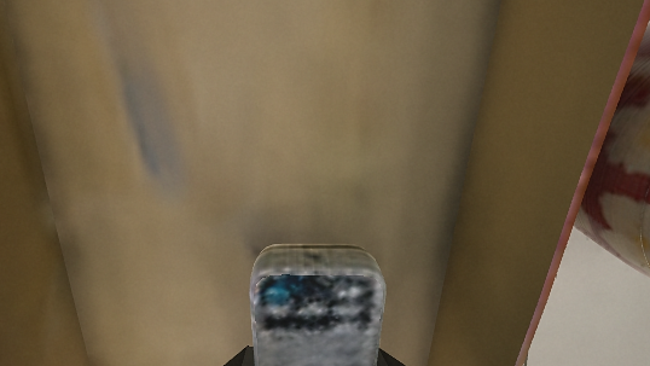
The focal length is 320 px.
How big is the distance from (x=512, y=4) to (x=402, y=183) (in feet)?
0.287

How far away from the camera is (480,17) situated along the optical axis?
144 mm

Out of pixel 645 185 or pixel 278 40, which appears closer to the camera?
pixel 645 185

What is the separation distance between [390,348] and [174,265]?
14.4cm

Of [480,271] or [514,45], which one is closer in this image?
[514,45]

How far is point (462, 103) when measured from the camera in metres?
0.158

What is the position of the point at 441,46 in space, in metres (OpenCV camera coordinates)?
(0.051, -0.061, 0.147)

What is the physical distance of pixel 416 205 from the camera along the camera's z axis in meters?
0.176

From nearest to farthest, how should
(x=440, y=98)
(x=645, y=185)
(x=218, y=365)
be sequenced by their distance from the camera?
(x=645, y=185), (x=440, y=98), (x=218, y=365)

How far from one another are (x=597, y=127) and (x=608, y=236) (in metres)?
0.047

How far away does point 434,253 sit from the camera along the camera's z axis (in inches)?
7.45

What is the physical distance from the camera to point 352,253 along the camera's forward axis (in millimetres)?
127

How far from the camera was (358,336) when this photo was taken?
5.06 inches

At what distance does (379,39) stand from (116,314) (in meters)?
0.211

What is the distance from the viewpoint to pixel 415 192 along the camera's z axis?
6.82 inches

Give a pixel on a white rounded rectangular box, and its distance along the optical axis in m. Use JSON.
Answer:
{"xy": [297, 320], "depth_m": 0.123}

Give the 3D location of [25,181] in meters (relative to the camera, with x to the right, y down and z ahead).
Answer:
(-0.142, -0.001, 0.136)

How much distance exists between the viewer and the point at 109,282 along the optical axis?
6.85 inches
